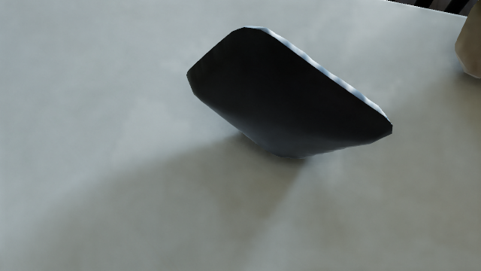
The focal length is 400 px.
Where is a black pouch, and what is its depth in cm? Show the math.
Location: (315, 105)
Edges: (211, 49), (349, 147)
Size in pixels = sqrt((349 - 211)^2 + (147 - 49)^2) = 169 px
Physical size ≈ 9.5 cm
Depth = focal length * physical size / size in pixels = 400 * 9.5 / 169 = 22.5 cm
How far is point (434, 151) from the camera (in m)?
0.292
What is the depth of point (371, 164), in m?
0.288
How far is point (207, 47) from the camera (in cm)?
32.2
